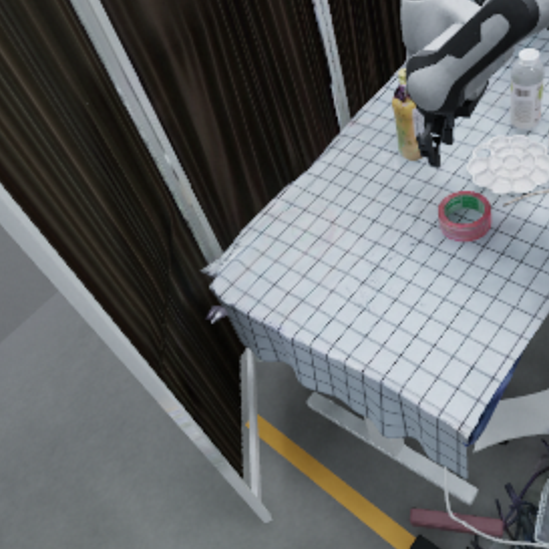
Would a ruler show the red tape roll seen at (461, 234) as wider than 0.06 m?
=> Yes.
